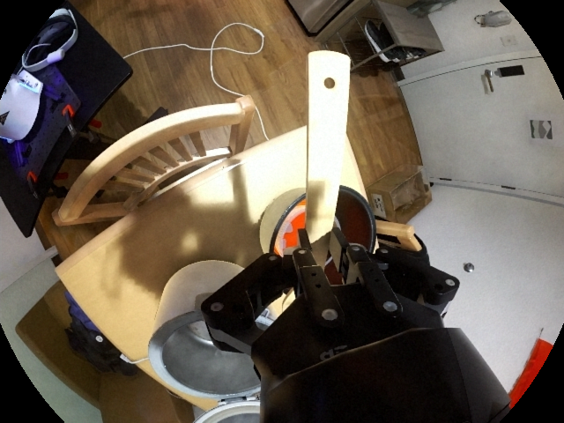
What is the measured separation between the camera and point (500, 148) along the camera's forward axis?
88.9 cm

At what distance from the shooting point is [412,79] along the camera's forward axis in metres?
1.316

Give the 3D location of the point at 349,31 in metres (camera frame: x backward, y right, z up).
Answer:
(-1.083, 0.500, 1.336)

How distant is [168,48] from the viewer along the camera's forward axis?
0.883 m

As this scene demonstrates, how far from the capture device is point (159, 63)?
0.889 m

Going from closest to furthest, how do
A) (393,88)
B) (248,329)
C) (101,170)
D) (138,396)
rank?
(248,329) → (101,170) → (138,396) → (393,88)

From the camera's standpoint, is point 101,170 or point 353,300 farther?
point 101,170

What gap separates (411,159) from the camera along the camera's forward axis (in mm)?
1677

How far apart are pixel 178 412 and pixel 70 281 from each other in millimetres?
669

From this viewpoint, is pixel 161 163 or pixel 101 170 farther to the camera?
pixel 161 163

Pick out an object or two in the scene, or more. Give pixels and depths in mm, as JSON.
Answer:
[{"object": "wooden chair", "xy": [161, 134], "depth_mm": 299}, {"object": "shoe", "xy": [374, 36], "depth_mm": 825}, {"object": "brown carton", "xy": [403, 196], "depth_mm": 1403}, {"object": "wooden spatula", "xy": [328, 110], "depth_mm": 114}]

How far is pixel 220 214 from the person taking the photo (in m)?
0.445

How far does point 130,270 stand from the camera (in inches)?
15.38

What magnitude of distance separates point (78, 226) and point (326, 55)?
1.556m

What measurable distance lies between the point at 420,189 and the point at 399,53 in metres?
1.150

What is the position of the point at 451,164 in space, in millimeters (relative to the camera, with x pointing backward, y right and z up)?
(-1407, 1521, 423)

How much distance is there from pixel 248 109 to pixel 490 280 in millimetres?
1253

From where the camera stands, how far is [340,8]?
0.799 m
